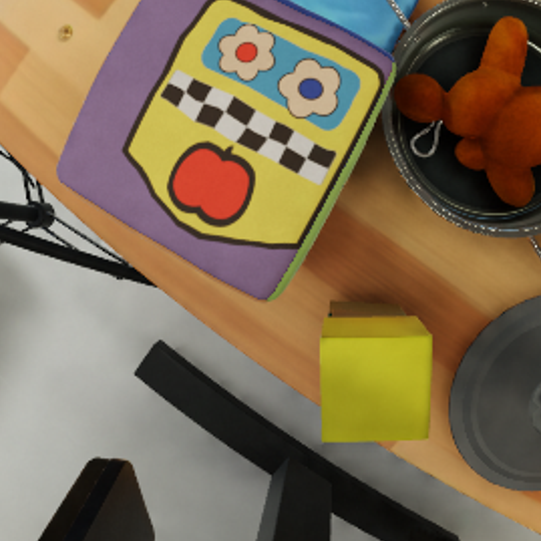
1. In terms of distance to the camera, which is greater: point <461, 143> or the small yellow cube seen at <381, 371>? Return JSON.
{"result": "point <461, 143>"}
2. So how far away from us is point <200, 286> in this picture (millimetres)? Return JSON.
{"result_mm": 227}
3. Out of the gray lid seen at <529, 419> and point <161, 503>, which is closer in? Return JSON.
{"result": "gray lid seen at <529, 419>"}
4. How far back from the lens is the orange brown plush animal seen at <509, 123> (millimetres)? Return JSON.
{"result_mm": 174}
